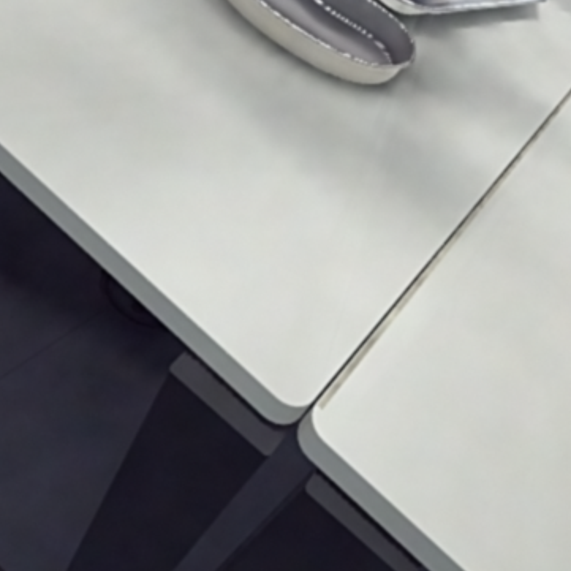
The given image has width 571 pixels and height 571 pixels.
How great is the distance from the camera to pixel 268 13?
1.670 ft

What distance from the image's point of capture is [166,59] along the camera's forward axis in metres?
0.459

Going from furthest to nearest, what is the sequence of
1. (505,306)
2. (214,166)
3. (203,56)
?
(203,56) > (505,306) > (214,166)

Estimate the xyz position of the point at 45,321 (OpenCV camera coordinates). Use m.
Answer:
(-0.355, 0.049, 1.171)

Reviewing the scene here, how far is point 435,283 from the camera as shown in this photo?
43.1 centimetres

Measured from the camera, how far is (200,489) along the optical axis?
0.401 meters

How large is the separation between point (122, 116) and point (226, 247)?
0.099 m

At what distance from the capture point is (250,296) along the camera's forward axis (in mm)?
370

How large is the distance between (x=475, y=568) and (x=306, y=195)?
209mm

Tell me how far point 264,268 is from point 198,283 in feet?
0.128

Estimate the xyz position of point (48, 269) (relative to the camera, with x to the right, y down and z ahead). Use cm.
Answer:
(-37.2, -3.0, 122.7)

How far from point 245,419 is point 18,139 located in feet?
0.569

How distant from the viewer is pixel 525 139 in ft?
1.936

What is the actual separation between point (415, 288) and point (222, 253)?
0.114 m

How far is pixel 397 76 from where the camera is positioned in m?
0.568

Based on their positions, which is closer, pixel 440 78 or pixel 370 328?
pixel 370 328

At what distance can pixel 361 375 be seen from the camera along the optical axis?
1.206ft

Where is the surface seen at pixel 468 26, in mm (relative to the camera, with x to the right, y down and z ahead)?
(179, -252, 692)

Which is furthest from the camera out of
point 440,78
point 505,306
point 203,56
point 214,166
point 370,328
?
point 440,78

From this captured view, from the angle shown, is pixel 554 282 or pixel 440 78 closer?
pixel 554 282

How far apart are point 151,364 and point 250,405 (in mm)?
865

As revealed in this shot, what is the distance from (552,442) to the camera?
39.2cm

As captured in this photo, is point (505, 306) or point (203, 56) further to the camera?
point (203, 56)
